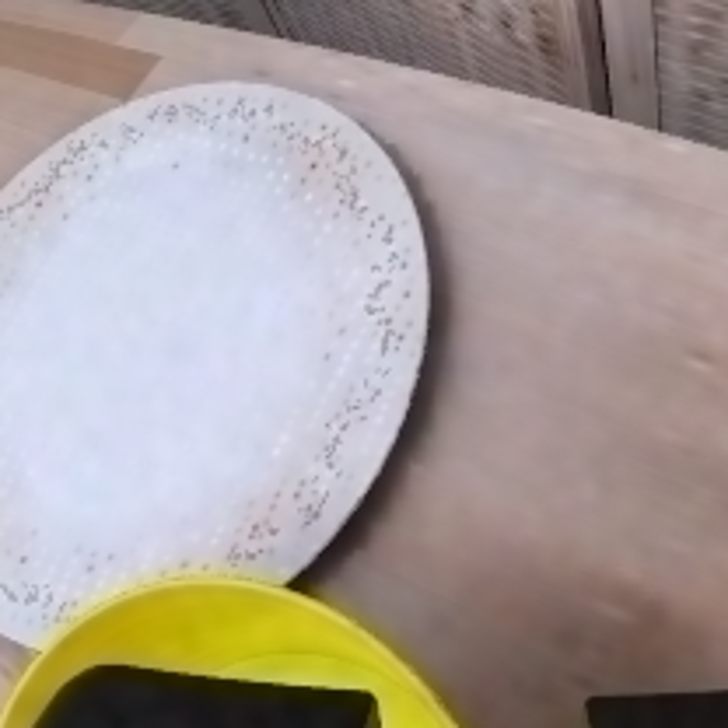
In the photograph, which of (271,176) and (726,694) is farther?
(271,176)

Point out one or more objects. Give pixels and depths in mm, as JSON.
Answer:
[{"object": "white plate", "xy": [218, 404], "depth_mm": 317}]

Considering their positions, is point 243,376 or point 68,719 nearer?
point 68,719

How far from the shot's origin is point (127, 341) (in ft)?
1.131

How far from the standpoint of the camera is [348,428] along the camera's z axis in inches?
11.18

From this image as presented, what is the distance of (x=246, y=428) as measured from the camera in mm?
309

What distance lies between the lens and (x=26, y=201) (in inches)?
15.29

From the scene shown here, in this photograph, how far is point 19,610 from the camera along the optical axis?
296 millimetres

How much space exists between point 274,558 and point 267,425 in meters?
0.054

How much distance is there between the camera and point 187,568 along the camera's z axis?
11.22 inches

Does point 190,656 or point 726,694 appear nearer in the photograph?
point 726,694

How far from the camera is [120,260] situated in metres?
0.365

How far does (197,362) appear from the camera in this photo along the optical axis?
12.93 inches

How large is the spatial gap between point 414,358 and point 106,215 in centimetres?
18.1

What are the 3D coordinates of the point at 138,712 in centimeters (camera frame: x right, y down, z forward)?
(-1.3, 2.0, 4.5)

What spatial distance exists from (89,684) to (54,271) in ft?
1.176

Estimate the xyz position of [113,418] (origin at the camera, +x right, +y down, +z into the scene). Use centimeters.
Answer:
(-10.1, 2.2, 33.1)

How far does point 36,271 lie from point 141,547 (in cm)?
15.2
